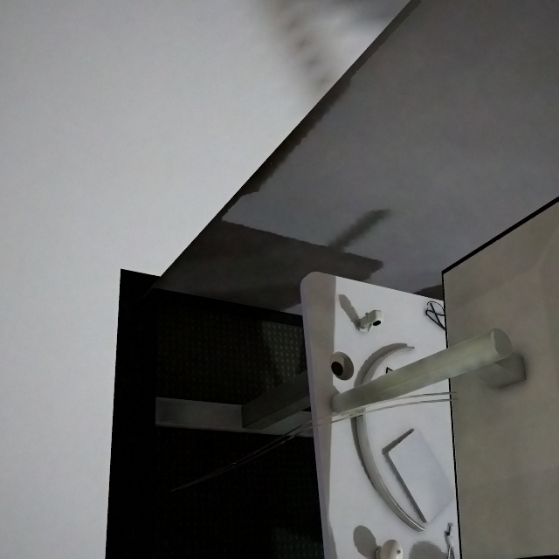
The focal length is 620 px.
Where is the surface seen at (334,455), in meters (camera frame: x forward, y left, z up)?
(1.234, -0.108, -0.349)

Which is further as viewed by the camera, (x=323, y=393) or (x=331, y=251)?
(x=331, y=251)

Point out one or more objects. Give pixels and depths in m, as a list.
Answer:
- small white gadget (373,318): 1.368 m
- flat trackpad (424,492): 1.303 m

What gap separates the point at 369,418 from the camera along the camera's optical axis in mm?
1323

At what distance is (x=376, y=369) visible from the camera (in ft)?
4.49

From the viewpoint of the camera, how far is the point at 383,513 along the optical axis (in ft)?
4.06

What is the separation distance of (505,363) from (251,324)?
1.51 m

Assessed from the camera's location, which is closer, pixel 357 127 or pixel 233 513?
pixel 357 127

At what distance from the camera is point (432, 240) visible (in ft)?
6.53

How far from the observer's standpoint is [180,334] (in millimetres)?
2235

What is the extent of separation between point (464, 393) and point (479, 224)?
927mm

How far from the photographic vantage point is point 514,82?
1.38m

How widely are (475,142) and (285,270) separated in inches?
30.92

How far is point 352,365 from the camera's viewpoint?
4.477ft

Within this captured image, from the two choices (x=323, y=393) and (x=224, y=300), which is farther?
(x=224, y=300)

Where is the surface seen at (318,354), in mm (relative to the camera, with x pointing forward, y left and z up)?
(1323, -83, -159)

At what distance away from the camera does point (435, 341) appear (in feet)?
5.05

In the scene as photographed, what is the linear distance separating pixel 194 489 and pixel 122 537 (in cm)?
27.2
